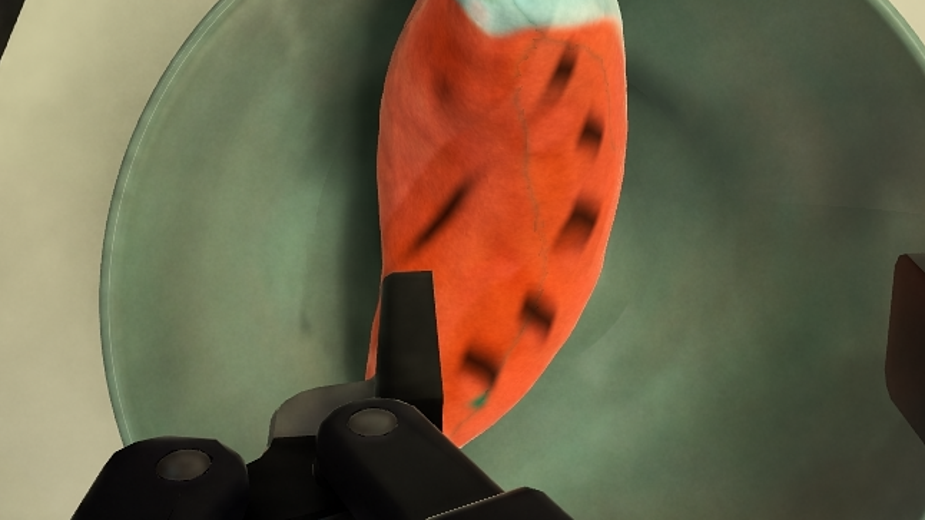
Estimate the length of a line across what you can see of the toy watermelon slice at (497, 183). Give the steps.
Actual size: about 5.2 cm
Opposite edges: (376, 175), (619, 191)
Apparent size = sqrt((619 - 376)^2 + (191 - 175)^2) = 244 px
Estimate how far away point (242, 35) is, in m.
0.228
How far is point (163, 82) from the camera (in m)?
0.217
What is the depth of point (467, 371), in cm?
26.6
